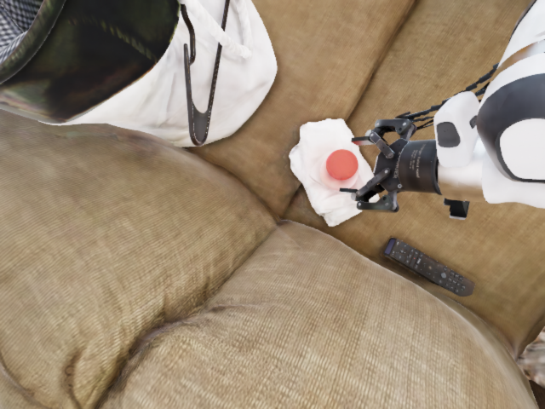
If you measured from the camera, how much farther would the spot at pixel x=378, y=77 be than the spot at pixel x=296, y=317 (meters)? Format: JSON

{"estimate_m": 0.232}

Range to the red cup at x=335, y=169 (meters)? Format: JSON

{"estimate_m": 0.492}

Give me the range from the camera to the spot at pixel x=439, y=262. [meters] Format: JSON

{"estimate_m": 0.557}

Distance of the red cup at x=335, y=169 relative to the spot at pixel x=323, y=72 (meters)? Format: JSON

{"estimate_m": 0.233}

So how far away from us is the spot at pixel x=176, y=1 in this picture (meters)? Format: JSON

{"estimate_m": 0.286}

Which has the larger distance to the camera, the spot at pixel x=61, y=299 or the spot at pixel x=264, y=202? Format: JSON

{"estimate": "spot at pixel x=264, y=202"}

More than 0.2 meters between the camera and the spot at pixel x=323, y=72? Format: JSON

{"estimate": true}

